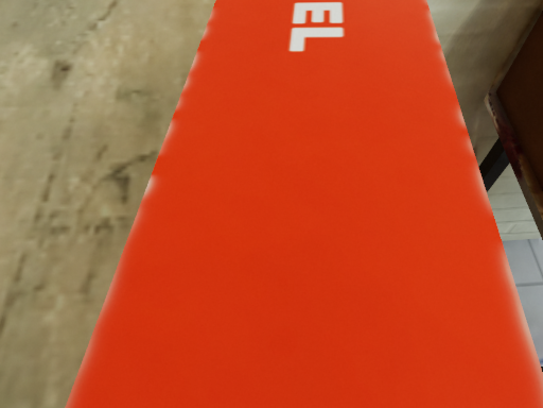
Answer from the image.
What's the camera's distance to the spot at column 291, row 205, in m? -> roughly 0.077 metres
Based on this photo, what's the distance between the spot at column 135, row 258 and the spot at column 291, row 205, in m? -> roughly 0.026 metres
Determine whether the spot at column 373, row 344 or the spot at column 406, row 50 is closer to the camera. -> the spot at column 373, row 344
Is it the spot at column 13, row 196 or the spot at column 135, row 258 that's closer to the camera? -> the spot at column 135, row 258
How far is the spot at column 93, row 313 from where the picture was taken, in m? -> roughly 0.232 metres
